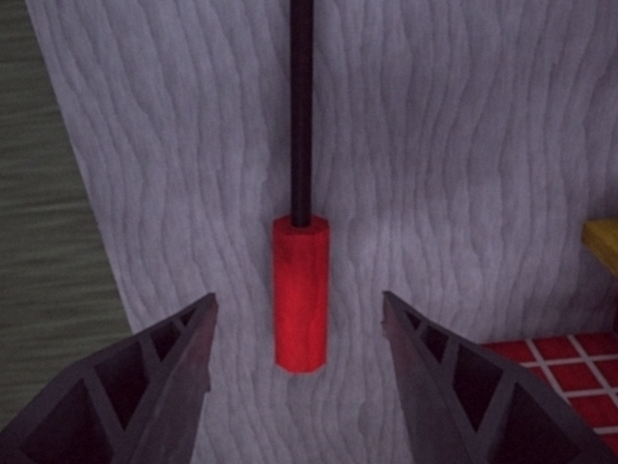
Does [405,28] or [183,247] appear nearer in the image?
[405,28]

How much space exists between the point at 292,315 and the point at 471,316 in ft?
0.18

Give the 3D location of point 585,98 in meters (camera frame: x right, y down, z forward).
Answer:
(0.064, -0.031, 0.126)

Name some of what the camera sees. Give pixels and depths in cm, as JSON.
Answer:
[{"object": "red-handled rod", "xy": [295, 262], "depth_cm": 12.8}]

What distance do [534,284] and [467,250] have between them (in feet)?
0.07

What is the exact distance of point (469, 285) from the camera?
0.15m

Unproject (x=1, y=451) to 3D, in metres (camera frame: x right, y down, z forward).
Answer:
(-0.037, 0.027, 0.065)

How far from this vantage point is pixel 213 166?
0.433 feet

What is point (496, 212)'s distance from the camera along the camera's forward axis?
13.9 centimetres

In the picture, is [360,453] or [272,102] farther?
[360,453]

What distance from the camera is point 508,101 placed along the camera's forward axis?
0.413 feet

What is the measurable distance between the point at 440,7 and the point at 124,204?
0.291 ft

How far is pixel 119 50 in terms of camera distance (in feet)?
0.39

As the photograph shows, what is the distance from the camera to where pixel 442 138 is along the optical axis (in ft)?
0.43

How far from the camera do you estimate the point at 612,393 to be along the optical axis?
0.446 ft

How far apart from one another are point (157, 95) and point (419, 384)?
3.37 inches

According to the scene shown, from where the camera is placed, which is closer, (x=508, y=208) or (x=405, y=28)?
(x=405, y=28)

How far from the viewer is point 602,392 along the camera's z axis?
0.14 metres
